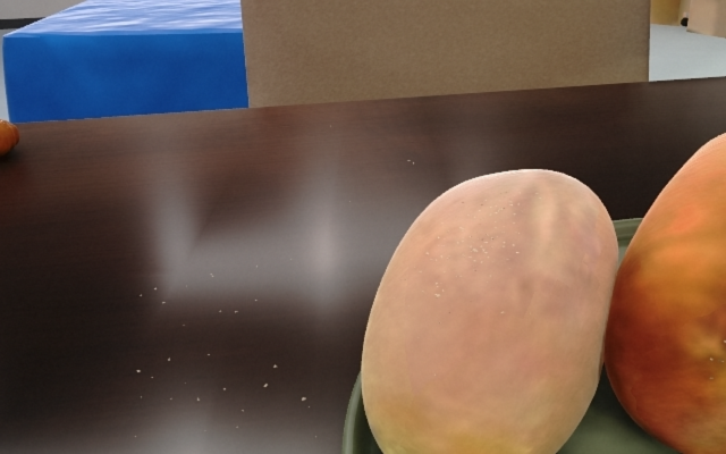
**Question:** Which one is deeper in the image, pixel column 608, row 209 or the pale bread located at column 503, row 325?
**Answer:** pixel column 608, row 209

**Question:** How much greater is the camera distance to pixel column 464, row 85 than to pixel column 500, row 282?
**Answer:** approx. 76.3 centimeters

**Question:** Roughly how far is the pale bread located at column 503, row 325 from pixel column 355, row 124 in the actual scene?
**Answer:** approx. 36.9 centimeters

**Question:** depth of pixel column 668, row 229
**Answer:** approx. 18.3 centimeters

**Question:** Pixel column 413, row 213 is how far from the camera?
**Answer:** approx. 35.1 centimeters

